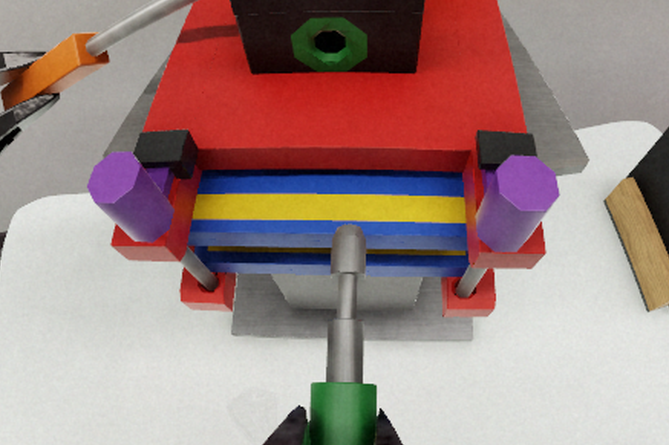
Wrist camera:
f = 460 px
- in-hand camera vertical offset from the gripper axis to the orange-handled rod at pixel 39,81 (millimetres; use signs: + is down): -88
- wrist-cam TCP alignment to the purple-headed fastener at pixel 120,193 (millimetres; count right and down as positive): (-58, -53)
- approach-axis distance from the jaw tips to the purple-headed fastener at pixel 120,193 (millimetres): 19
